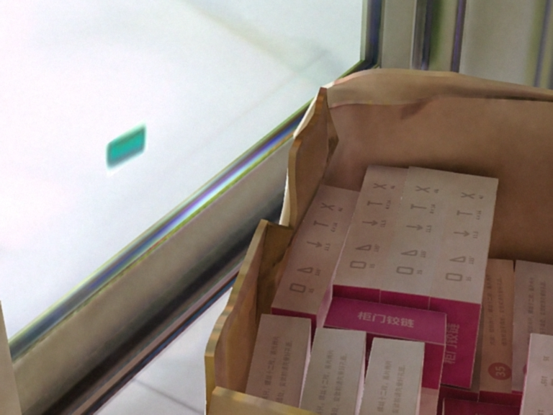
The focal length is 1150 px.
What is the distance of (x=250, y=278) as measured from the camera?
63.2 centimetres

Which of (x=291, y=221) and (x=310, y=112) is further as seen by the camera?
(x=310, y=112)

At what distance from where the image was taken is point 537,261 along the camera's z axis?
77.0 cm

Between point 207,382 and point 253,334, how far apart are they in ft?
0.618

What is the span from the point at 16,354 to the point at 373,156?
0.349 m

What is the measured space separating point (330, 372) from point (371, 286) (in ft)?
0.238

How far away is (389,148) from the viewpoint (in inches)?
28.61

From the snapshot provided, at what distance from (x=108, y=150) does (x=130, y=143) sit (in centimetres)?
2.8

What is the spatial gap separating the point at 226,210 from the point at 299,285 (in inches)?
18.41

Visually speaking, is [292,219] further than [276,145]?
No

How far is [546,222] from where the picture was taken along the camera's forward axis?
0.751m

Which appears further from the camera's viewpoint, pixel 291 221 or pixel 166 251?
pixel 166 251

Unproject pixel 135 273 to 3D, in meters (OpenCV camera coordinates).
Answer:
(-0.123, 0.057, 1.004)

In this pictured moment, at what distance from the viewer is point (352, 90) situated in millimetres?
735

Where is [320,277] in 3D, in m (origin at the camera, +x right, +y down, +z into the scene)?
(0.024, 0.039, 0.646)

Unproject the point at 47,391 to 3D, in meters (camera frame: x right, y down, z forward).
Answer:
(-0.189, 0.152, 0.951)

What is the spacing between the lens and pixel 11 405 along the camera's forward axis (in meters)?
0.841

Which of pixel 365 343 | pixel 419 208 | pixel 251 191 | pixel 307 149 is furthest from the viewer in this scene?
pixel 251 191

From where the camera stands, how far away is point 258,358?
0.592 metres

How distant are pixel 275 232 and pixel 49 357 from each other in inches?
14.45

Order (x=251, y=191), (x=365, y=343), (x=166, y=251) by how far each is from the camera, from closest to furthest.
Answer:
1. (x=365, y=343)
2. (x=166, y=251)
3. (x=251, y=191)

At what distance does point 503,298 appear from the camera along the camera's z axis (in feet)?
2.395

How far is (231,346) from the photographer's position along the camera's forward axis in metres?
0.623
